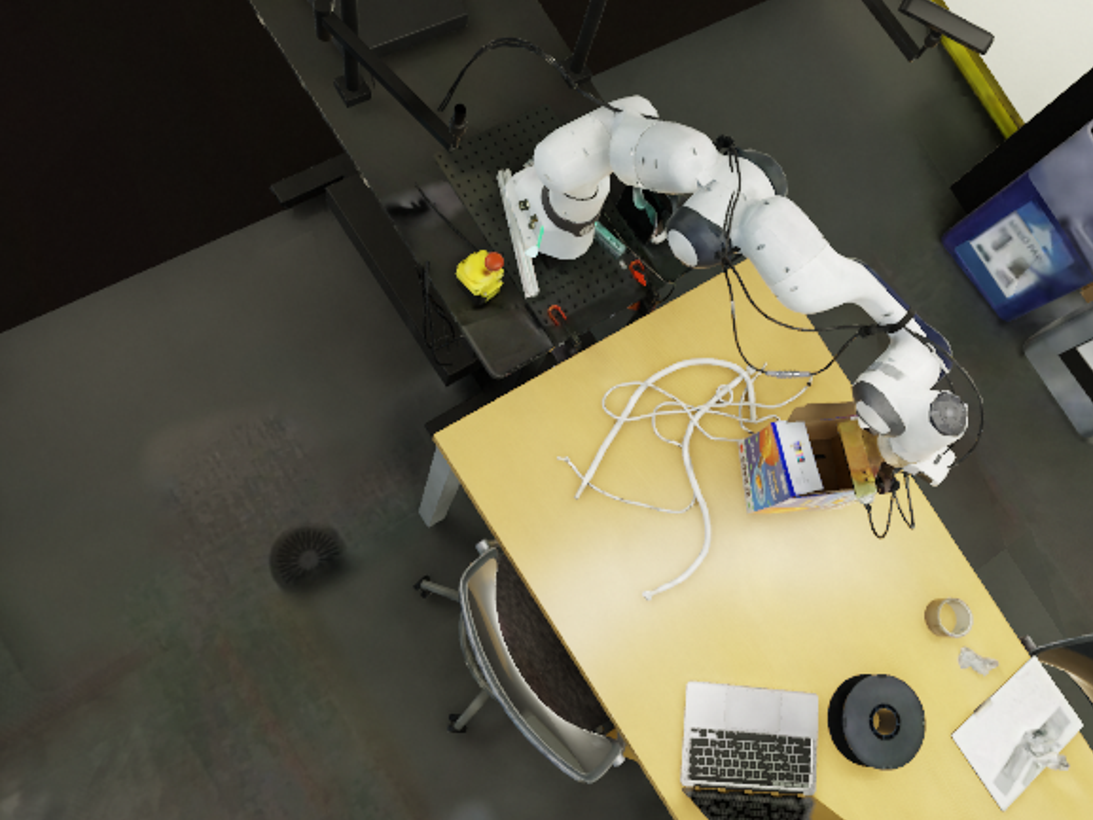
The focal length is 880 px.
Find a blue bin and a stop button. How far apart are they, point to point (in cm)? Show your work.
Blue bin: pixel (1040, 245), depth ≈ 311.1 cm
Stop button: pixel (487, 283), depth ≈ 185.0 cm
Difference in the image plane ≈ 182.5 cm
Depth difference = 311.1 - 185.0 = 126.1 cm
Straight-line distance = √(difference in the image plane² + depth difference²) = √(182.5² + 126.1²) = 221.8 cm
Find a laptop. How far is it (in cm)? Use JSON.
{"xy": [764, 724], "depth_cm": 188.4}
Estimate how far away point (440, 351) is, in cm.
269.5
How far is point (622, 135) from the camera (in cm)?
146.5
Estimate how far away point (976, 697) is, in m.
2.03
